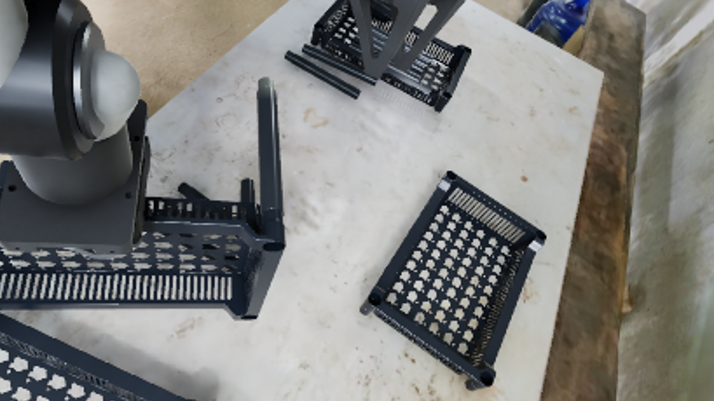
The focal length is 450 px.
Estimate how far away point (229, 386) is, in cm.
46.2
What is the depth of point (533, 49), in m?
0.963
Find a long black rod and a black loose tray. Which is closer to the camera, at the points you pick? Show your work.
Long black rod: pixel (323, 74), depth ≈ 72.2 cm
Black loose tray: pixel (454, 63), depth ≈ 83.6 cm
Comparison: 72.2 < 83.6
Closer to the camera: long black rod
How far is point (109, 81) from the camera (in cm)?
15.6
